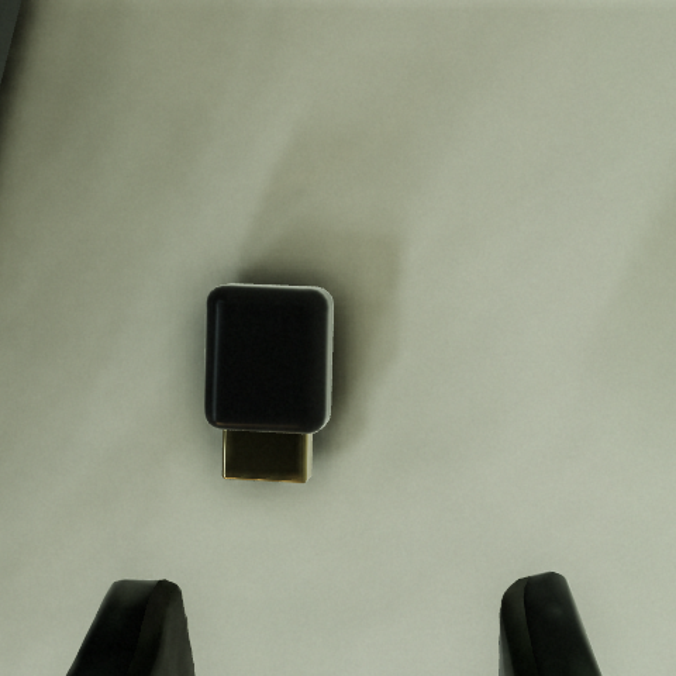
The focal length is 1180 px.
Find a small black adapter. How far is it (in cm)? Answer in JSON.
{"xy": [279, 369], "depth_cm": 15.9}
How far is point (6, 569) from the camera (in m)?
0.176
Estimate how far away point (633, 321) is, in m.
0.162
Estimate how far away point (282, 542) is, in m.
0.171
